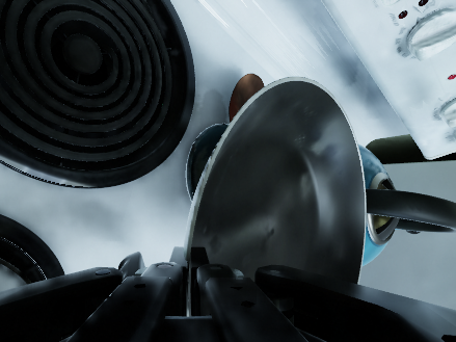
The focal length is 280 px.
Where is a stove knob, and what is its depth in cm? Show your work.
Position in the image: (428, 31)
Endpoints: (429, 15), (447, 47)
Size in the image = √((447 − 429)² + (47 − 15)²) = 37 px
True size ≈ 3.9 cm
Depth = focal length × true size / size in the image = 280 × 3.9 / 37 = 29.5 cm
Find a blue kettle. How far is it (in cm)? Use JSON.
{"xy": [430, 212], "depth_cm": 27.6}
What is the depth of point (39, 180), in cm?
22.8
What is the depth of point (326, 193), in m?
0.24
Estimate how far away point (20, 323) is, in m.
0.06
